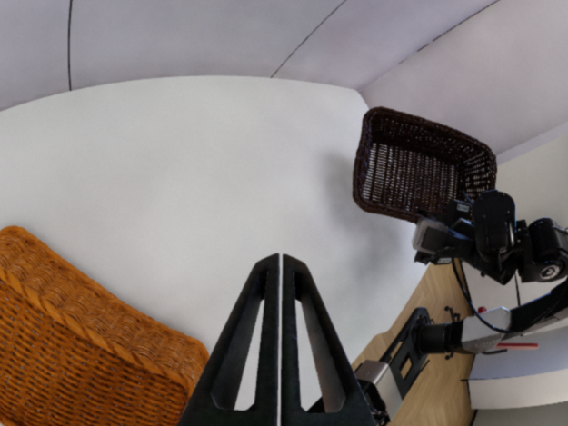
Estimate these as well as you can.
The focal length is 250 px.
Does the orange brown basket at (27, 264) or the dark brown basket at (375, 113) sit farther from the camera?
The dark brown basket
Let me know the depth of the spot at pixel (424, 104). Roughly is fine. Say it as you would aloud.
Sixty-two centimetres
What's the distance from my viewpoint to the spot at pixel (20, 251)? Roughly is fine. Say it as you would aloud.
Fourteen centimetres
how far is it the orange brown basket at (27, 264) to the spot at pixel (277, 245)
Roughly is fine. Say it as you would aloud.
Thirty-two centimetres
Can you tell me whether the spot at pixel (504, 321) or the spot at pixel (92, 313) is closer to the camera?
The spot at pixel (92, 313)
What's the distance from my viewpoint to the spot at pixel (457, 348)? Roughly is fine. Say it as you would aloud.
Forty-one centimetres
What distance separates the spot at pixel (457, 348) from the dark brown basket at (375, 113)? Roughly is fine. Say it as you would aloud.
Fifty-three centimetres
